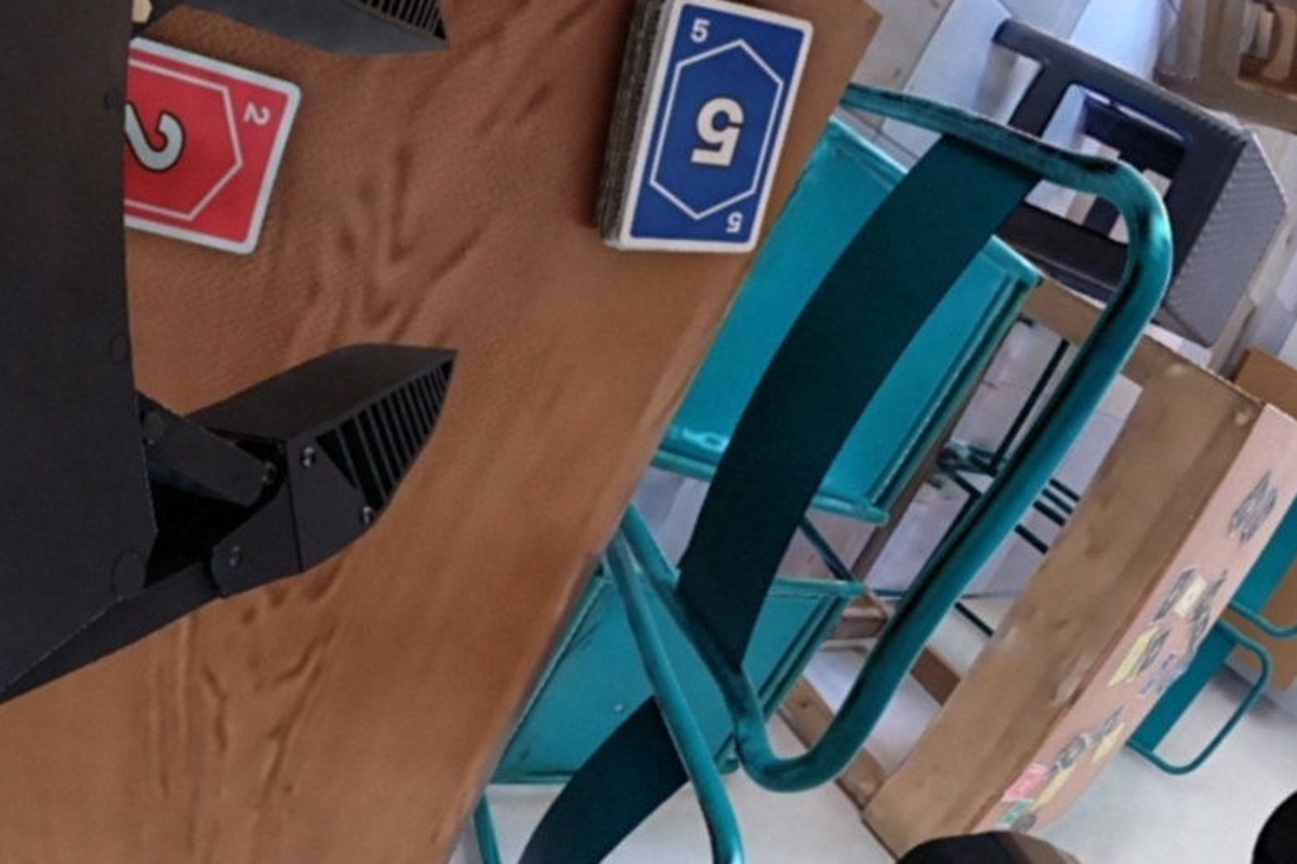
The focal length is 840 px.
So how long's the blue card located at (735, 93), in inches?
3.3 inches
checking depth order, the dark grey stool located at (1208, 224) or the teal chair located at (811, 360) nearer the camera?
the teal chair
depth of the blue card located at (735, 93)
(in inches)
10.5 inches
